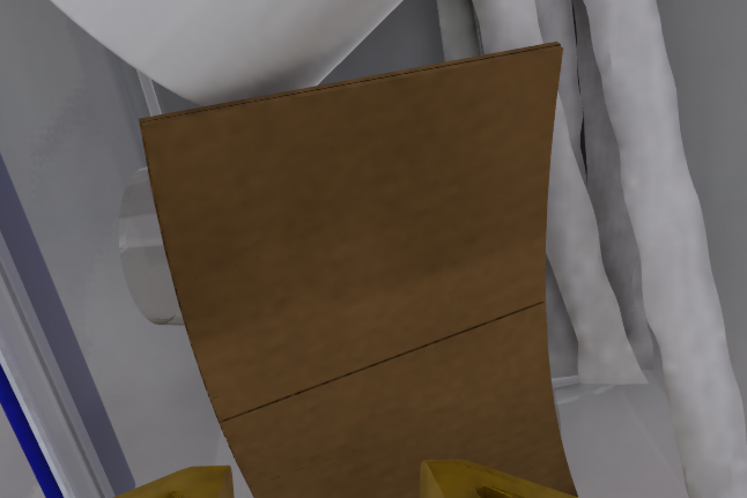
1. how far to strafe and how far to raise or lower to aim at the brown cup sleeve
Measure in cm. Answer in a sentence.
In the plane perpendicular to the gripper's axis, the tool must move to align with the brown cup sleeve by 0.6 cm to the right and 2.6 cm up.
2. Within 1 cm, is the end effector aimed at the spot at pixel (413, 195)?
Nope
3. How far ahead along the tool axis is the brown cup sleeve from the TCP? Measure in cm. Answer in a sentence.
Along the tool axis, the brown cup sleeve sits beyond the tool tip by 2.8 cm.
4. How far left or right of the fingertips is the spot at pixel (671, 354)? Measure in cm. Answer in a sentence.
Lining my fingers up with the spot at pixel (671, 354) takes a sideways move of 5.8 cm to the right.
